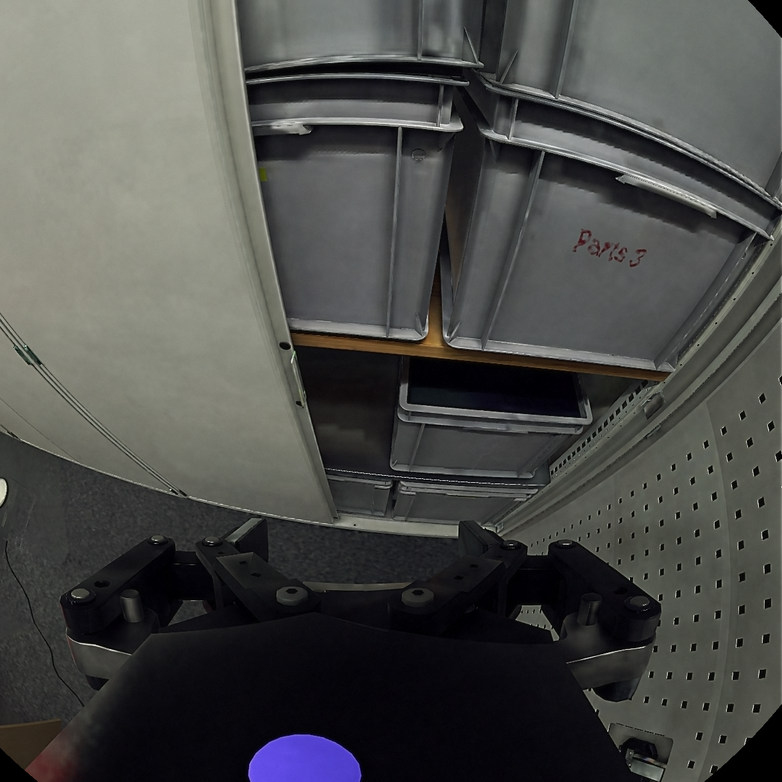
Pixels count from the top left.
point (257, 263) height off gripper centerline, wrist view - 220 mm up
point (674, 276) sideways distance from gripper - 366 mm right
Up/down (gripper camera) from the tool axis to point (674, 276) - Up
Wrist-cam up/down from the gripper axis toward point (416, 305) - Up
